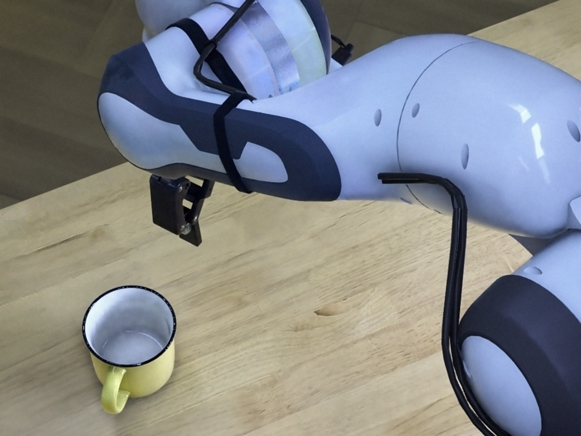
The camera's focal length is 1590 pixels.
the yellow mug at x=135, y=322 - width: 0.09 metres
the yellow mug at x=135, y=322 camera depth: 1.70 metres
